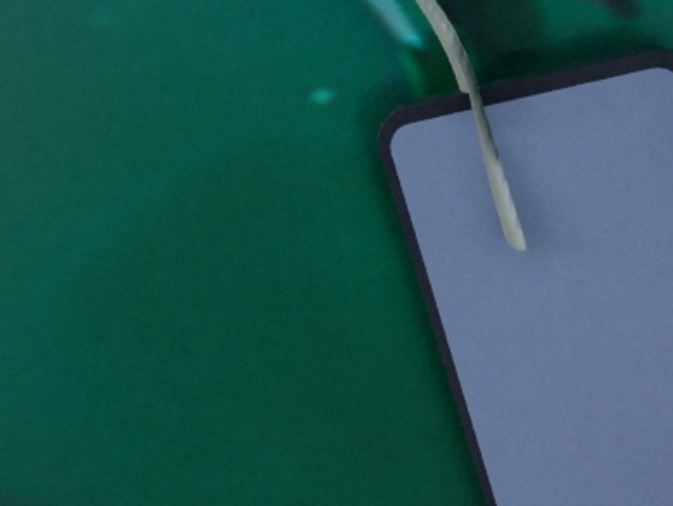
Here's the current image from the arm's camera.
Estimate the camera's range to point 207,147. Around 191 millimeters.
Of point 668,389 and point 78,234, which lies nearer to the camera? Point 668,389.
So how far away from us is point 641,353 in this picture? Around 173 millimeters.
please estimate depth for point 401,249 Around 189 millimeters.
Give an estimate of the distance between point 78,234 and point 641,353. Around 157 millimeters.
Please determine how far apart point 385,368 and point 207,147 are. Around 78 millimeters.
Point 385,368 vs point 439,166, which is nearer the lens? Point 439,166.
